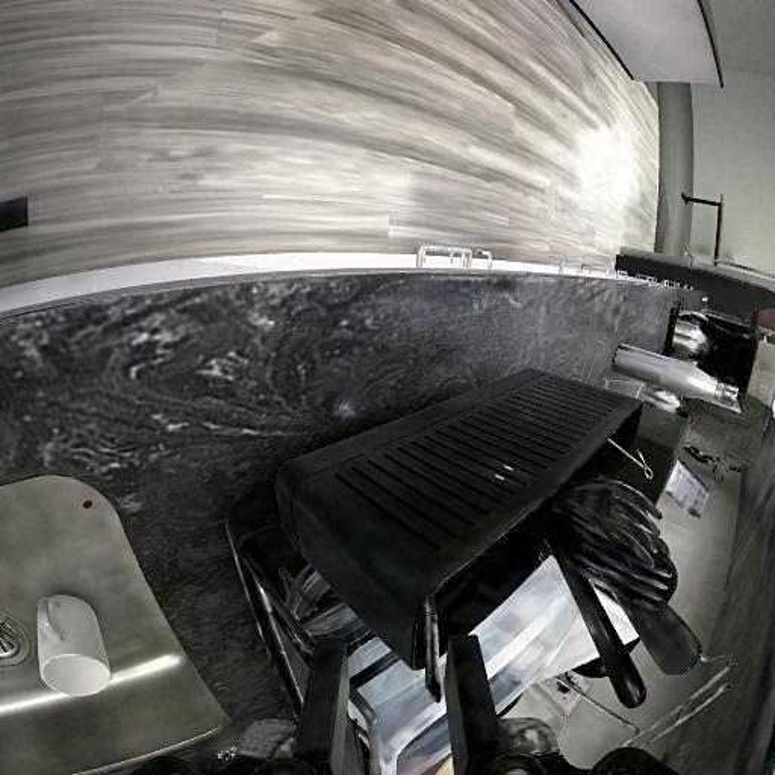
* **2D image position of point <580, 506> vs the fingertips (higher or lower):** Higher.
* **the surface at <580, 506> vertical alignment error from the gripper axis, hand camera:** 0.004 m up.
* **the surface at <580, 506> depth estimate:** 0.163 m.
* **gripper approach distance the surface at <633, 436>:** 0.196 m.
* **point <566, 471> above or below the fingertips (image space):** Above.
